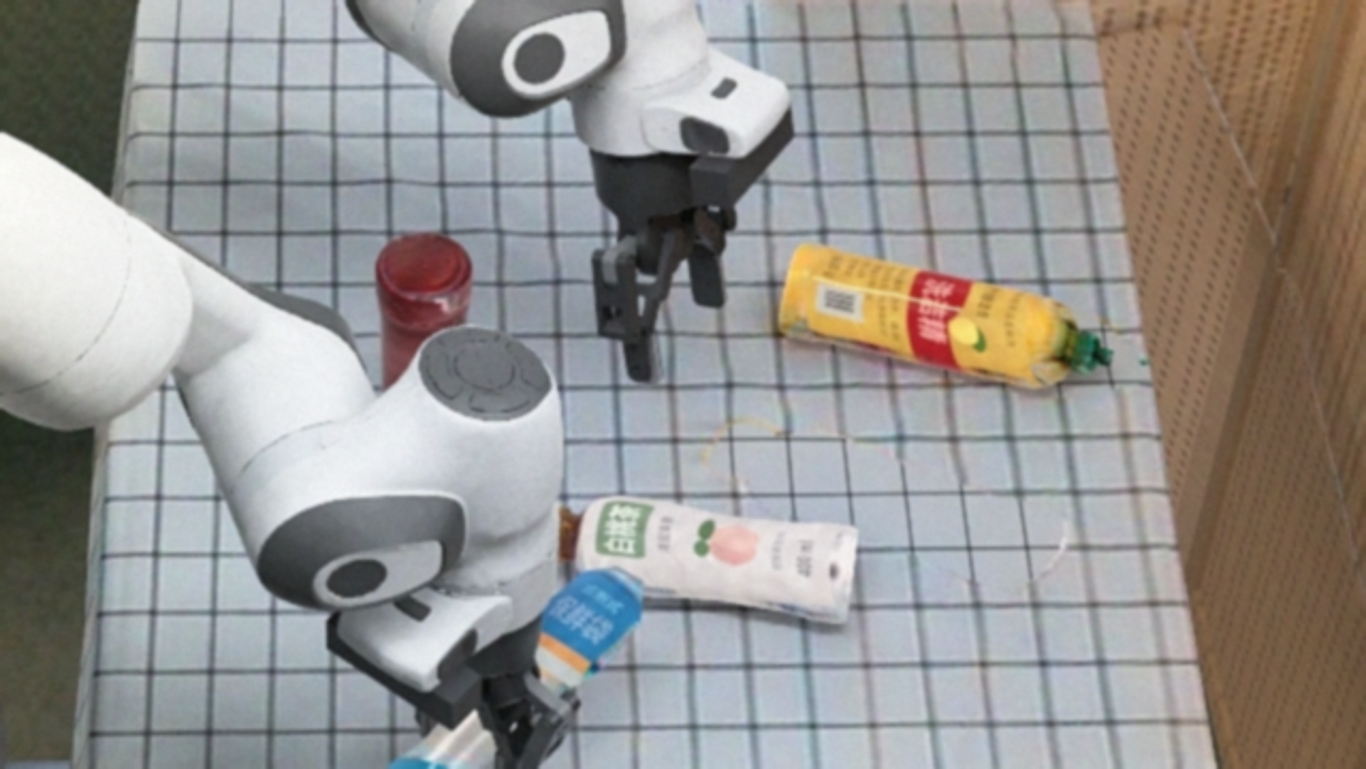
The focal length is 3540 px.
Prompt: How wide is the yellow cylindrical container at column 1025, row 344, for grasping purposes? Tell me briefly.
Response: roughly 0.06 m

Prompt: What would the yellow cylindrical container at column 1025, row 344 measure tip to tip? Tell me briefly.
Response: About 0.20 m, I think.

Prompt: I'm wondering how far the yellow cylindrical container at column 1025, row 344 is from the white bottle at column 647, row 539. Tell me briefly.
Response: approx 0.32 m

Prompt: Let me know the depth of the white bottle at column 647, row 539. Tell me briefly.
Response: 2.28 m.

